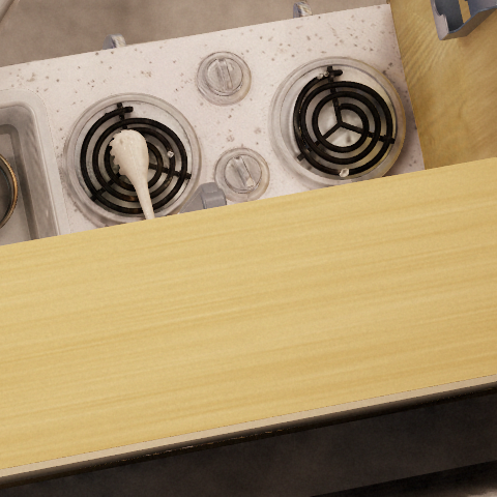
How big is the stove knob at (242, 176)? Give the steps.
Physical size ≈ 3.6 cm
Opposite edges: (242, 154), (242, 192)
Size in the image = 192 - 154 = 38 px
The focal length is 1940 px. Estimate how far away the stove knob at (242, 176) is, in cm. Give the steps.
Distance from the camera = focal length · physical size / size in the image = 1940 · 3.6 / 38 = 183.8 cm
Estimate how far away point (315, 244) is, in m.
1.395
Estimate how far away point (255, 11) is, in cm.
251.0
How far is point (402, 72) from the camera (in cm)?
188.6
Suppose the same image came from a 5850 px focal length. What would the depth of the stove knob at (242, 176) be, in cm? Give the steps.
Distance from the camera = focal length · physical size / size in the image = 5850 · 3.6 / 38 = 554.2 cm
